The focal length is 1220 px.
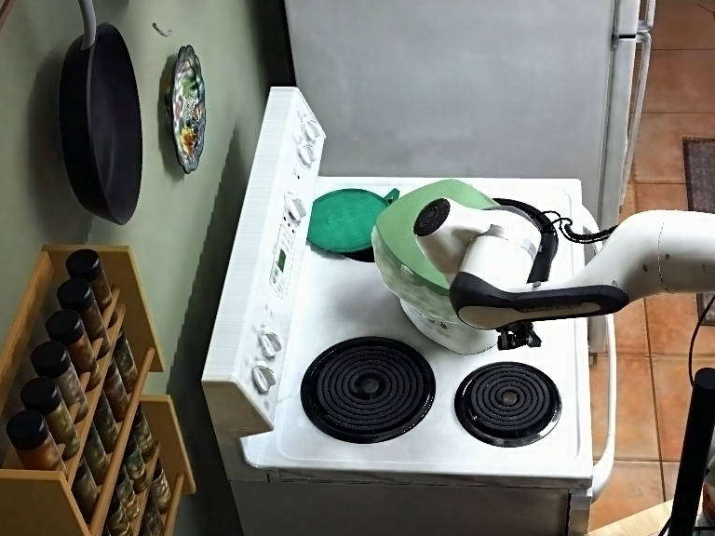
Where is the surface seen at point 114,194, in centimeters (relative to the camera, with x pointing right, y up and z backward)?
(-32.4, 9.8, -163.2)

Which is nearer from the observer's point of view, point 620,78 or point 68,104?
point 68,104

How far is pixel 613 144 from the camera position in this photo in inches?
109.42

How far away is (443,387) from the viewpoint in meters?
2.217

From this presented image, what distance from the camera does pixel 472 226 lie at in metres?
1.737

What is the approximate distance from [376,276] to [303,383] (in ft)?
0.983

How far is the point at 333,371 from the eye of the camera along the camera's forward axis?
227.7 centimetres

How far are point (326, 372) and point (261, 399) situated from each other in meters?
0.262

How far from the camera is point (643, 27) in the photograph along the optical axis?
8.386 feet

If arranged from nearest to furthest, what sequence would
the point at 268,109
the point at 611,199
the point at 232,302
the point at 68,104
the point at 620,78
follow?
the point at 68,104 < the point at 232,302 < the point at 268,109 < the point at 620,78 < the point at 611,199

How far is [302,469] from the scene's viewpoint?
211.6 centimetres

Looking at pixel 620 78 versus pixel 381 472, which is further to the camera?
pixel 620 78

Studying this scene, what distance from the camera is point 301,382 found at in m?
2.251

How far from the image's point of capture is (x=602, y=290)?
1596 millimetres

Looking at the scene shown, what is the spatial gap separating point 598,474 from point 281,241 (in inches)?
27.68

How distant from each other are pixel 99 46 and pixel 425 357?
3.087ft

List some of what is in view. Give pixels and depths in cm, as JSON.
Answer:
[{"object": "refrigerator door", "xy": [616, 111], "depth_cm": 270.9}, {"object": "freezer door", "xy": [630, 20], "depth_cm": 253.5}, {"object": "oven door", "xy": [583, 508], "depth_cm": 211.8}]

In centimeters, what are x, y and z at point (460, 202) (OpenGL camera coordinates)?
(18.7, 11.9, -221.0)
